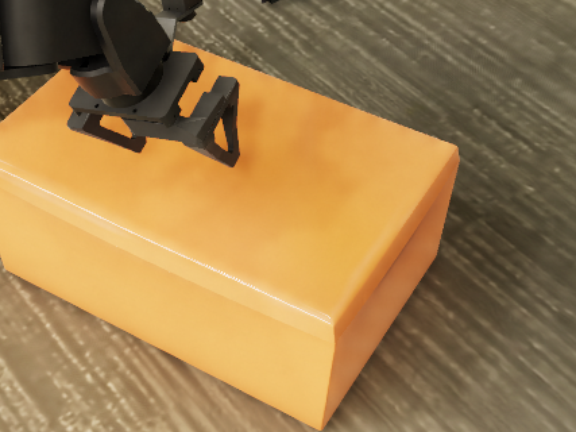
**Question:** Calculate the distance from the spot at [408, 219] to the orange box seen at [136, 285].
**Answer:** approximately 25.9 centimeters

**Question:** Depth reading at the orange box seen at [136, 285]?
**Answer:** approximately 96.2 centimeters

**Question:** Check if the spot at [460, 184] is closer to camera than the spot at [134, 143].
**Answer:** nope

